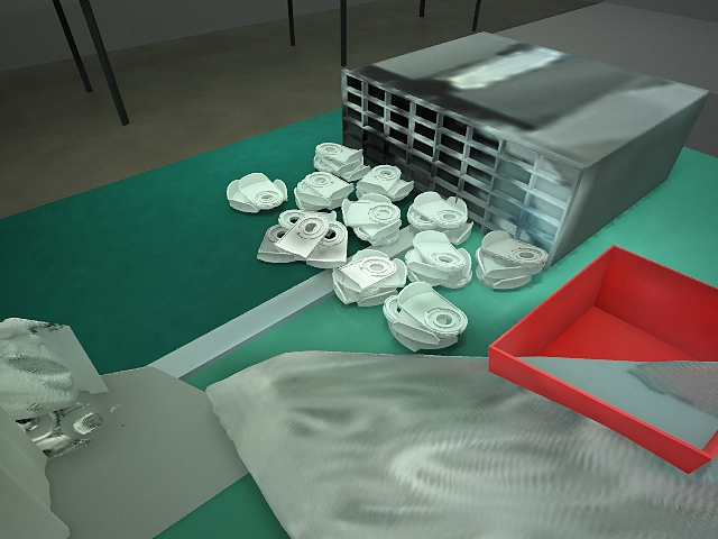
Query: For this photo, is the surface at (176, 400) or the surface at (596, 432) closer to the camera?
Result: the surface at (596, 432)
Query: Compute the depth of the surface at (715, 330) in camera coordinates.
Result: 51.7 cm
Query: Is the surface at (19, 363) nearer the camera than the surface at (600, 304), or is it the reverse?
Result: the surface at (19, 363)
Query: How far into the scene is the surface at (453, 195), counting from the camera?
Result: 74.8 cm
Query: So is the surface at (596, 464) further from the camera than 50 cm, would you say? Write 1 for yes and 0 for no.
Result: 0
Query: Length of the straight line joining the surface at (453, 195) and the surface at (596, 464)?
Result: 46.0 cm
